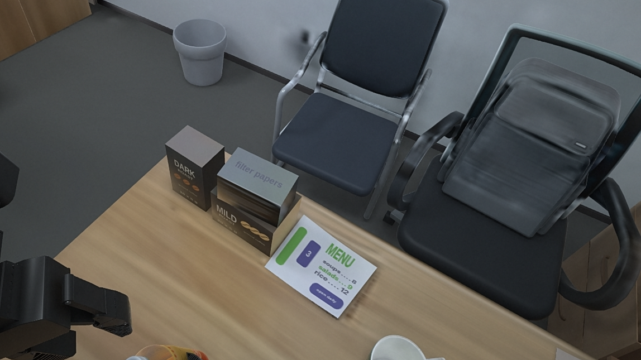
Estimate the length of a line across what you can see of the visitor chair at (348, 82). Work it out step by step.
True span ≈ 45.9 cm
Edge pixels: (302, 63), (413, 110)
Span in the image = √((413 − 302)² + (110 − 63)²) = 121 px
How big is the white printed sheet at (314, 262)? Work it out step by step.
True span ≈ 17.5 cm
Edge pixels: (284, 240), (356, 293)
Span in the image = √((356 − 284)² + (293 − 240)²) = 89 px
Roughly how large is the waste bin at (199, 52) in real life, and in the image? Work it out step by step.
True span ≈ 36.3 cm
Edge pixels: (196, 85), (201, 17)
Span in the image = √((201 − 196)² + (85 − 17)²) = 68 px
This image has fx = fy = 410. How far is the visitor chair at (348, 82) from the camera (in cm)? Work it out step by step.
Depth = focal length × true span / span in the image = 410 × 45.9 / 121 = 155.5 cm
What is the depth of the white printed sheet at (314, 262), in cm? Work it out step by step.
Depth = focal length × true span / span in the image = 410 × 17.5 / 89 = 80.6 cm
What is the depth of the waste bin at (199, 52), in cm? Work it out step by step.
Depth = focal length × true span / span in the image = 410 × 36.3 / 68 = 218.9 cm
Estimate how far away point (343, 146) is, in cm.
163.9
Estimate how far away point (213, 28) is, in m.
2.247
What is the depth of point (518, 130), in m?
1.204
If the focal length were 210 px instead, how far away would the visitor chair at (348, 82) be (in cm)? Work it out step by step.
Depth = focal length × true span / span in the image = 210 × 45.9 / 121 = 79.7 cm
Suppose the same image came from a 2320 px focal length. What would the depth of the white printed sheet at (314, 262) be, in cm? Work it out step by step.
Depth = focal length × true span / span in the image = 2320 × 17.5 / 89 = 456.2 cm
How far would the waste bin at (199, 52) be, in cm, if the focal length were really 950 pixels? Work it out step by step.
Depth = focal length × true span / span in the image = 950 × 36.3 / 68 = 507.1 cm
